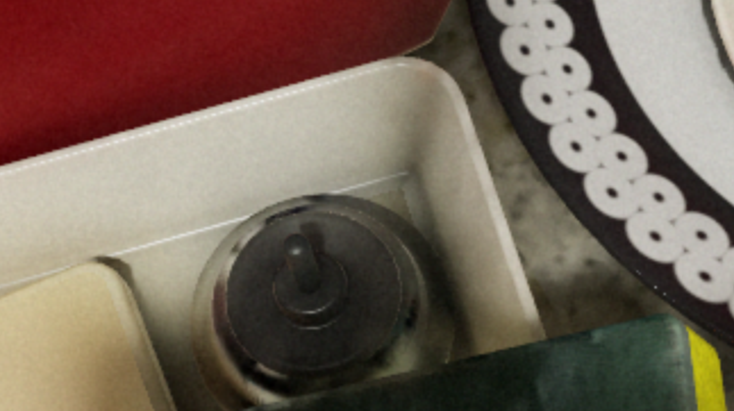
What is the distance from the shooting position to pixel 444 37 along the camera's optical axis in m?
0.314

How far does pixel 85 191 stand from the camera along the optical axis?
10.75 inches

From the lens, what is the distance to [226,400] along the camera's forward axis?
27.3 centimetres

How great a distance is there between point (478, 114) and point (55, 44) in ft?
0.370

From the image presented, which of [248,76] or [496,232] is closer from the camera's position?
[496,232]

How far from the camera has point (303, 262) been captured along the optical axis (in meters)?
0.238

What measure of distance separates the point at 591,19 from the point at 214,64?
9.6cm

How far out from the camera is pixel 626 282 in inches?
11.16

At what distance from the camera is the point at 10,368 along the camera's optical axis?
26.8cm

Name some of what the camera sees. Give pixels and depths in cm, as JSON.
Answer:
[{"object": "beige soap bar", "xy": [21, 380], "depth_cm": 26.7}]

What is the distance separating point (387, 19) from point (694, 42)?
7.7 centimetres

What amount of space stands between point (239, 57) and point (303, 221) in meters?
0.041

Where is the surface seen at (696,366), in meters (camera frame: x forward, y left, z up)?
(0.202, -0.057, -0.028)

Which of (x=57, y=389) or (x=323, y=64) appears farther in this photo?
(x=323, y=64)

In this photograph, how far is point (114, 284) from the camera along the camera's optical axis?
0.899 ft

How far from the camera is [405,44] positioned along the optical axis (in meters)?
0.305

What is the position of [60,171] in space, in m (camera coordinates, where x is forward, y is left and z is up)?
(0.266, 0.070, 0.008)

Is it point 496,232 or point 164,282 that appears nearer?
point 496,232
